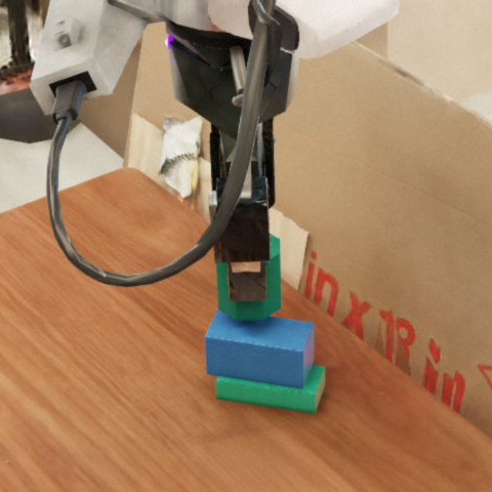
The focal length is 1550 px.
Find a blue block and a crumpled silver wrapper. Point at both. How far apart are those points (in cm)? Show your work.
Blue block: pixel (285, 343), depth ≈ 89.8 cm
Crumpled silver wrapper: pixel (183, 153), depth ≈ 112.4 cm
Difference across the image ≈ 13.9 cm
Depth difference = 112.4 - 89.8 = 22.6 cm
Distance = √(difference across the image² + depth difference²) = √(13.9² + 22.6²) = 26.5 cm
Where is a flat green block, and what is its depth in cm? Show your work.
Pixel: (301, 402)
Edges: (216, 389), (323, 389)
Size in the image = 323 - 216 = 107 px
Physical size ≈ 6.4 cm
Distance from the camera = focal length · physical size / size in the image = 1550 · 6.4 / 107 = 92.7 cm
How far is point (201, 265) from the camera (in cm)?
104.6
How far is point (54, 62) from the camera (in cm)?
75.9
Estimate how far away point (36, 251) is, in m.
1.069
